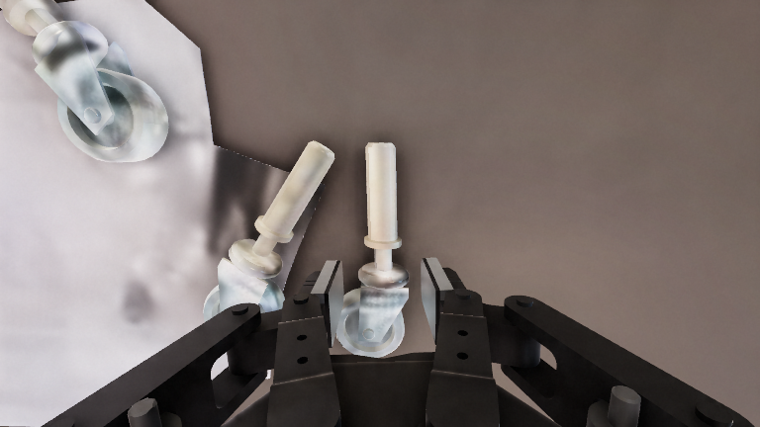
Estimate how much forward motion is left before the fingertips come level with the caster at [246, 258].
6 millimeters.
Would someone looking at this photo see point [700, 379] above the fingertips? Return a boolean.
False.
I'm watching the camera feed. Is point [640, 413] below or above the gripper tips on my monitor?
Below.
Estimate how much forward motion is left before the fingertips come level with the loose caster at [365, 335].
13 millimeters.
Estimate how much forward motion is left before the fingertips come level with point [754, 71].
21 millimeters.
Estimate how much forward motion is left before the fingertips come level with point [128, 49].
25 millimeters.
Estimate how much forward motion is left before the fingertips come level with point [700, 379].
33 millimeters.
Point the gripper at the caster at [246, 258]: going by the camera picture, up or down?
Up.
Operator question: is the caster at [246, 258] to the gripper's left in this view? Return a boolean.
True
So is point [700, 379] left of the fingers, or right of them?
Right.
